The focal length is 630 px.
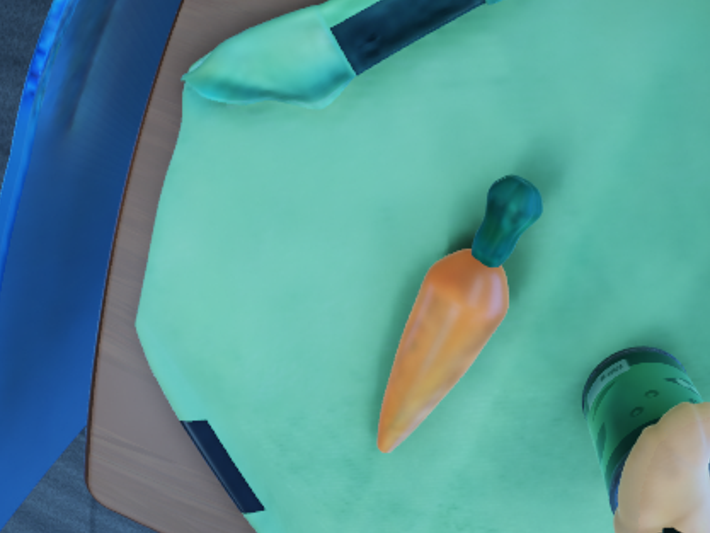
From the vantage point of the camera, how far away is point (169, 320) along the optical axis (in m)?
0.249

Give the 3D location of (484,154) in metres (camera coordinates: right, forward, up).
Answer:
(0.042, 0.207, 0.038)

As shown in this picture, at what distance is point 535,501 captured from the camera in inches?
9.75

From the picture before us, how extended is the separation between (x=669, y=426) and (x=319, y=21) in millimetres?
164

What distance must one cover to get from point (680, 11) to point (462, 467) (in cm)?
19.6

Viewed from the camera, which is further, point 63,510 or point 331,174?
point 63,510

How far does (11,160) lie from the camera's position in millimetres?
243

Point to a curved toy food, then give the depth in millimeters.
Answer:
[678,499], 144 millimeters

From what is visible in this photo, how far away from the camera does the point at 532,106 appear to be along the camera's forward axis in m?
0.199

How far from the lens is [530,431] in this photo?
23.7cm

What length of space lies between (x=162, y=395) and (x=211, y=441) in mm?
30

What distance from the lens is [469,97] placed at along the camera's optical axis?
0.202 m

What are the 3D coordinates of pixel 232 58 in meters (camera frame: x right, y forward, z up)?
(-0.044, 0.206, 0.070)

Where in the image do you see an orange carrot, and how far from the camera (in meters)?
(453, 305), 0.194 meters

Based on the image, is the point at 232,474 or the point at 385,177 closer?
the point at 385,177

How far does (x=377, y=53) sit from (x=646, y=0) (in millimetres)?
90

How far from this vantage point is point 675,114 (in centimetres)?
19.0

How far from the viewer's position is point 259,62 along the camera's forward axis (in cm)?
20.5
